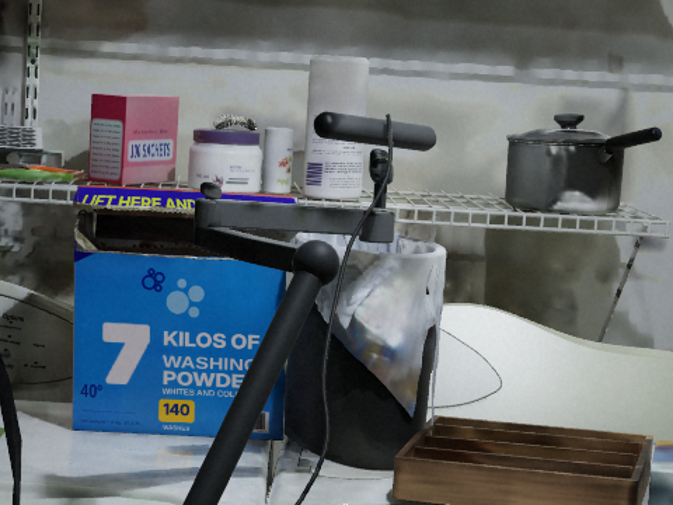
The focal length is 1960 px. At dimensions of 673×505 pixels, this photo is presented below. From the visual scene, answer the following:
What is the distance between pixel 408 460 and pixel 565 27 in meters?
1.046

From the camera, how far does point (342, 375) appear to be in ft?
7.920

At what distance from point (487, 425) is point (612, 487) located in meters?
0.315

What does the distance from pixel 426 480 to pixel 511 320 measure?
0.546 meters

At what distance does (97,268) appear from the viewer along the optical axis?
8.313ft

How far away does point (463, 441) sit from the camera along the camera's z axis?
2.404 metres

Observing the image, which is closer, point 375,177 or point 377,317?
point 375,177

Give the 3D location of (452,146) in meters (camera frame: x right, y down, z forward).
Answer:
(0.183, -0.167, 3.096)

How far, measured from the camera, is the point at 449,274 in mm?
3119

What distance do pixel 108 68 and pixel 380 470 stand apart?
3.074ft

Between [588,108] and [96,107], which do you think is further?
[588,108]

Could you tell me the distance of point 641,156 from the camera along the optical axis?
312.0cm

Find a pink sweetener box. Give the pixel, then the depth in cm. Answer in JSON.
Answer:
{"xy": [121, 135], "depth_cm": 280.0}

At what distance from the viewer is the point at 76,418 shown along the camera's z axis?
100.67 inches

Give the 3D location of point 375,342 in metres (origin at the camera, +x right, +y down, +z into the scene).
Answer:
(0.047, 0.110, 2.372)

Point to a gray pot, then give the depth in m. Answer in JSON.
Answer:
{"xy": [583, 173], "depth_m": 2.779}

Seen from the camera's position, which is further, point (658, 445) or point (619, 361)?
point (619, 361)

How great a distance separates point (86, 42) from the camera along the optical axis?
303.5 cm

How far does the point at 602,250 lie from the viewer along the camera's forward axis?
313.3cm
